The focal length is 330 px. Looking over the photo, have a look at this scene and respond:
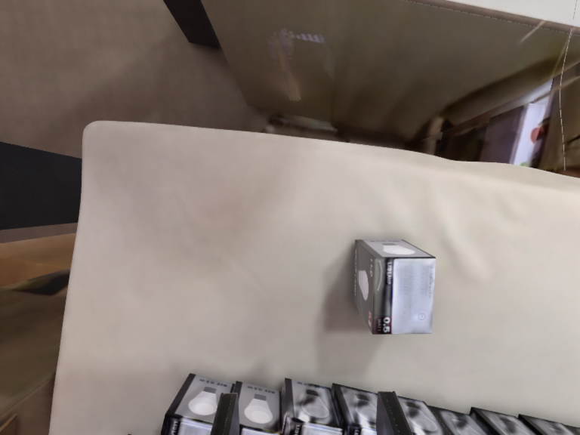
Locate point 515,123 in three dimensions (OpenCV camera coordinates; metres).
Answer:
(0.507, -0.212, 0.749)

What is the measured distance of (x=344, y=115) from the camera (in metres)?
1.090

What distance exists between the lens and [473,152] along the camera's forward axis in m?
0.943

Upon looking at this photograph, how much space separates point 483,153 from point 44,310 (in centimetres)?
98.8

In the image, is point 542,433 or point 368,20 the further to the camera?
point 368,20

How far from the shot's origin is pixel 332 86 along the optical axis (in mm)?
862

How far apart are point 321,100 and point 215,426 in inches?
38.32

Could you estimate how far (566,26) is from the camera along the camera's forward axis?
18.62 inches

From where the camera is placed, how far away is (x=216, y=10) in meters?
0.611

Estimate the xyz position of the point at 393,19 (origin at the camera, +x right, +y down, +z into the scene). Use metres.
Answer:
(0.166, -0.317, 0.533)

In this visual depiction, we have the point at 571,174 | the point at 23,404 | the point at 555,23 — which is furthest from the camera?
the point at 571,174

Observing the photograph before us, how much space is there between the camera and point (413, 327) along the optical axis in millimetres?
210

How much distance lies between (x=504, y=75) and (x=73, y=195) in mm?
805

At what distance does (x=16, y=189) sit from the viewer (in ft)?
1.474

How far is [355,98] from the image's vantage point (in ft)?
2.995

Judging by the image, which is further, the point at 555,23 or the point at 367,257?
the point at 555,23

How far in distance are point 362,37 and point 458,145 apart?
600 mm
